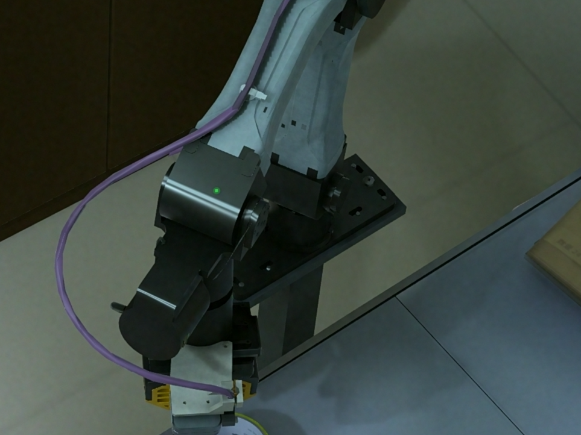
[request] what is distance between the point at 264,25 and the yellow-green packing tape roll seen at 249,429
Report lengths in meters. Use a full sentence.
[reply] A string stretched from the point at 264,25 to the yellow-green packing tape roll seen at 249,429 would measure 0.4 meters.
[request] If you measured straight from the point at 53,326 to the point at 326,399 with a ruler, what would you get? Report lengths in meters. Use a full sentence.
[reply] The point at 53,326 and the point at 326,399 sit about 1.0 meters from each other.
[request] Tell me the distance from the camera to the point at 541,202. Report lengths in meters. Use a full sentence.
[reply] The point at 541,202 appears at a camera distance of 2.7 meters.
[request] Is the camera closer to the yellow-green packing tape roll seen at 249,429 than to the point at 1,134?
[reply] yes
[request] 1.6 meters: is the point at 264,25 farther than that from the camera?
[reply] yes
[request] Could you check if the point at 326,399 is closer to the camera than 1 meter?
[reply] no
